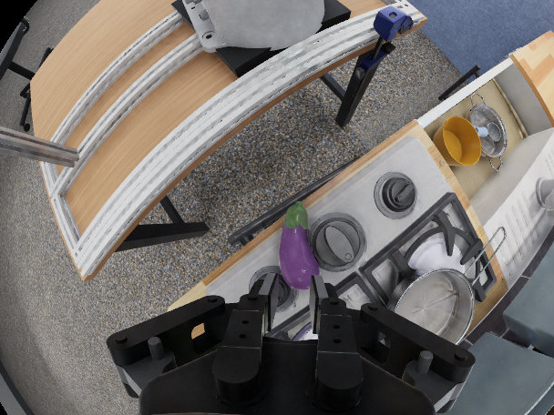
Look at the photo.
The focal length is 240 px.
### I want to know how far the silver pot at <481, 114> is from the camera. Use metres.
0.335

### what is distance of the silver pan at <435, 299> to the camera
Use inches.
8.7

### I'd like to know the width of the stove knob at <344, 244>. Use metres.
0.047

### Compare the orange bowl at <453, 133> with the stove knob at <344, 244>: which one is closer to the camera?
stove knob

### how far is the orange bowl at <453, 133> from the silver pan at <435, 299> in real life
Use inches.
11.3

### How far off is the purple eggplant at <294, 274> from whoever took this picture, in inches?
7.9

